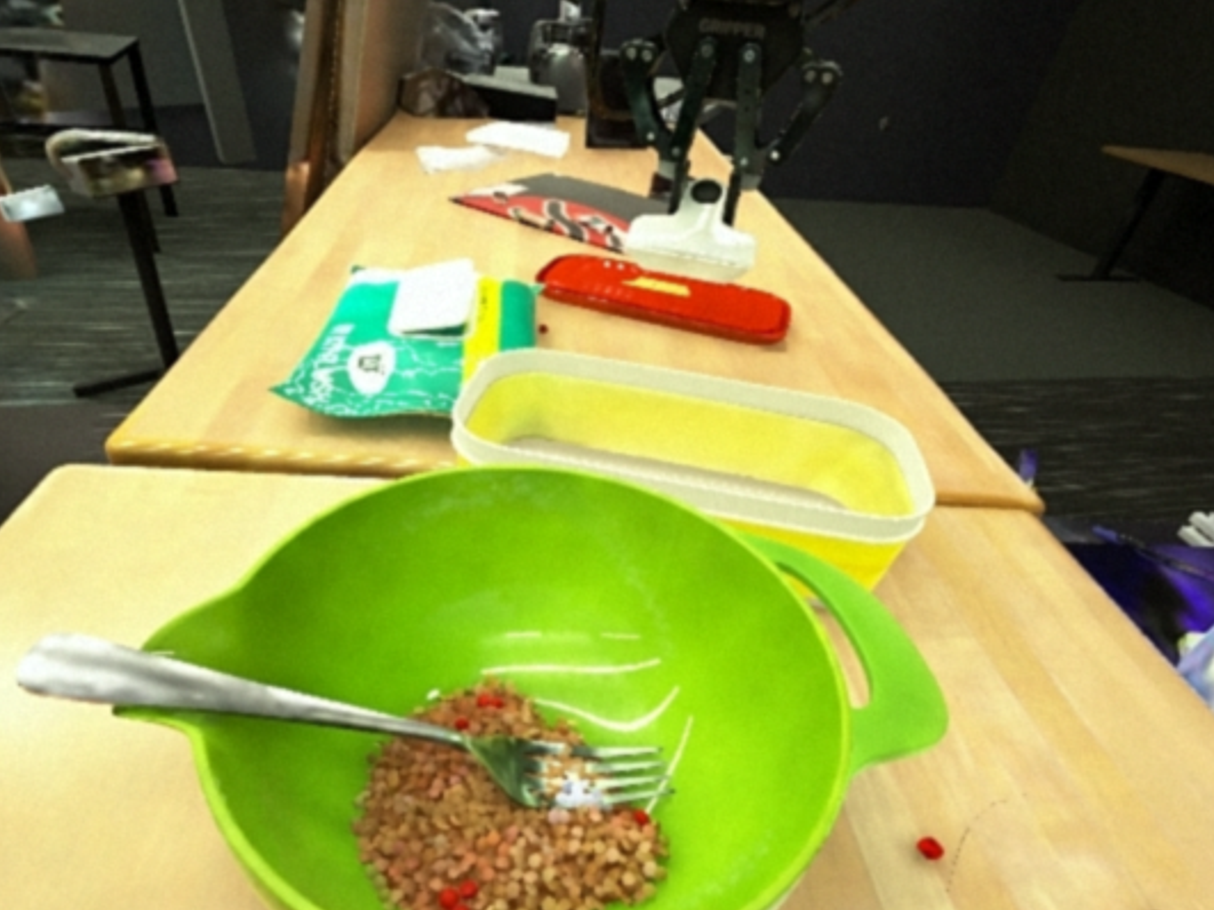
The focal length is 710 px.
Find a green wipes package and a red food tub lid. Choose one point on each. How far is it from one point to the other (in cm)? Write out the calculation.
Green wipes package: pixel (403, 350), depth ≈ 45.0 cm
Red food tub lid: pixel (737, 309), depth ≈ 64.9 cm
Offset in the image plane ≈ 27.4 cm
Depth offset = 64.9 − 45.0 = 19.9 cm
Distance = √(offset in the image plane² + depth offset²) = √(27.4² + 19.9²) = 33.9 cm
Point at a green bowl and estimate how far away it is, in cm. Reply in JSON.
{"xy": [522, 559], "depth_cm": 30.1}
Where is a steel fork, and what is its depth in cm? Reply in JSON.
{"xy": [154, 687], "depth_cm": 19.5}
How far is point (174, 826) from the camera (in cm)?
24.6
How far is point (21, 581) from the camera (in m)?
0.325
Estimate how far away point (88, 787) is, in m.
0.253
